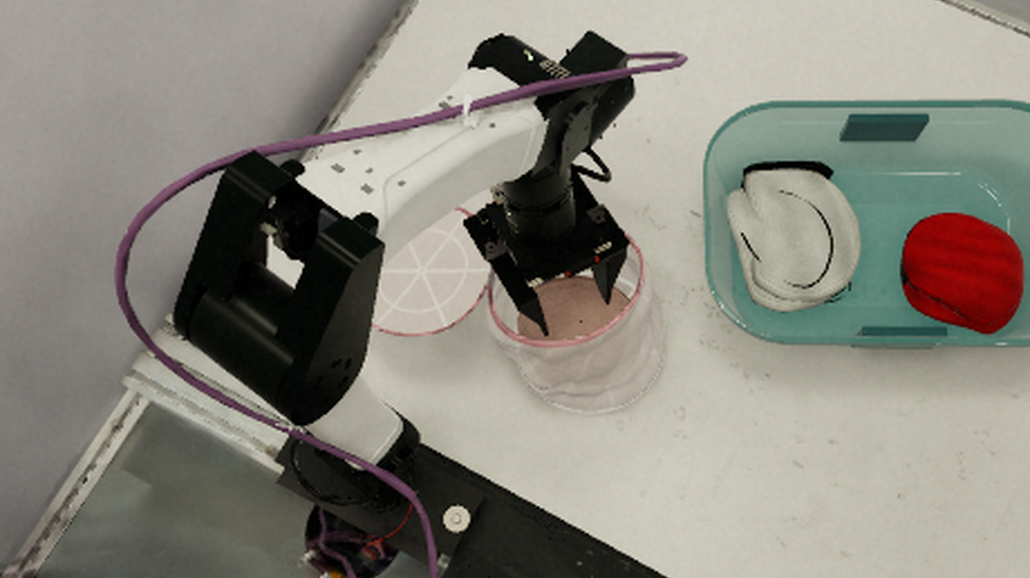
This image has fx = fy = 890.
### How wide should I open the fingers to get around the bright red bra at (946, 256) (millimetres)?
117 millimeters

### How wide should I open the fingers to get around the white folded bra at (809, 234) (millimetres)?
123 millimeters

